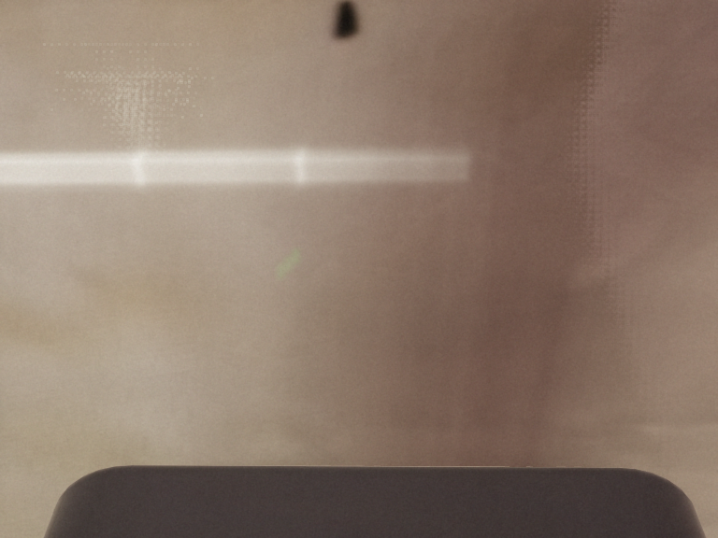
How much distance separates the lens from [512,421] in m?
0.15

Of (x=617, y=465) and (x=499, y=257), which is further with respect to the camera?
(x=617, y=465)

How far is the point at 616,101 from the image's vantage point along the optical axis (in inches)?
4.21

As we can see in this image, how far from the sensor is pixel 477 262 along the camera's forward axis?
0.12 meters

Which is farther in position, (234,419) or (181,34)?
(234,419)

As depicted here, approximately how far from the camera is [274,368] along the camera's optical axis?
142 millimetres

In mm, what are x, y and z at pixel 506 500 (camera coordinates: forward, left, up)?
(74, -14, -22)

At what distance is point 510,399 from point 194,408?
61 millimetres

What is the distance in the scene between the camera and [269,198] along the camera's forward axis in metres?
0.12

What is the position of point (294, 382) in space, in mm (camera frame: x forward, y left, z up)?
(144, 12, -21)

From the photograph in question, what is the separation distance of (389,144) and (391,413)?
0.06 metres

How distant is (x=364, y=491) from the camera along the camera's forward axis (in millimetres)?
75

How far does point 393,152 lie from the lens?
11.3 cm

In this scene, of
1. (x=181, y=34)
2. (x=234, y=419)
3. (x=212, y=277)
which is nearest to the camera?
(x=181, y=34)

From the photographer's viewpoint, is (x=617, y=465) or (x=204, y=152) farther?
(x=617, y=465)

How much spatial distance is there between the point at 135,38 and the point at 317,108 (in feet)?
0.09

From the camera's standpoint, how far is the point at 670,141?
110 mm

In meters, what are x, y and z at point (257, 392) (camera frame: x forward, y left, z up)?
(0.146, 0.019, -0.024)

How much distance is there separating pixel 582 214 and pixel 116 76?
2.84 inches

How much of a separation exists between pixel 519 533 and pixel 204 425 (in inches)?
3.67

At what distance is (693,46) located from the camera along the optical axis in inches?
4.01

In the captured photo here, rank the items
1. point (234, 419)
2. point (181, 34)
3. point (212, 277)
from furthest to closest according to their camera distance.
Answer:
1. point (234, 419)
2. point (212, 277)
3. point (181, 34)

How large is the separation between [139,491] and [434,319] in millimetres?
69
